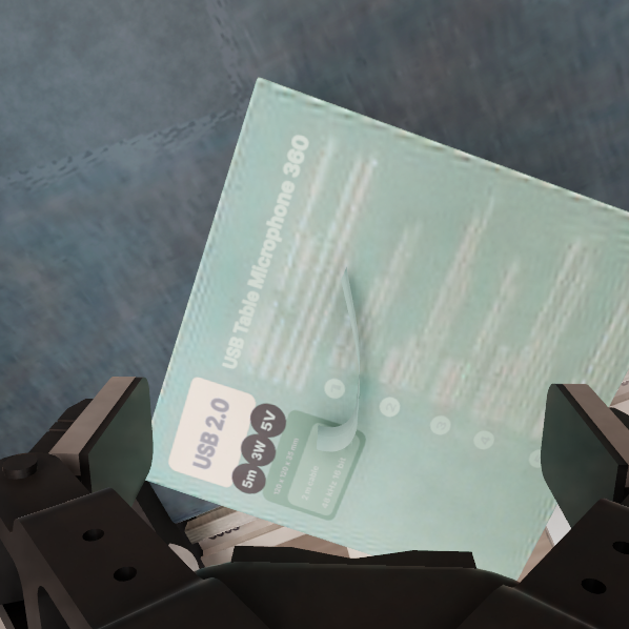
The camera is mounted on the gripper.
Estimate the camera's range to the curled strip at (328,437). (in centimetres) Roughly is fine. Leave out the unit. 26
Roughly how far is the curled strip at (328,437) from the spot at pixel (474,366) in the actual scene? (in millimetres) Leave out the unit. 60
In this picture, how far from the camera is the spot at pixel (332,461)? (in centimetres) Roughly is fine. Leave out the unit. 27
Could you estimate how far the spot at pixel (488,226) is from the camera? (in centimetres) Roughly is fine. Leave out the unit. 24
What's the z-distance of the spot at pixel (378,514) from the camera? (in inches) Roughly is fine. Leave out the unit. 11
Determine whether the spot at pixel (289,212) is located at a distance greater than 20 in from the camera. No
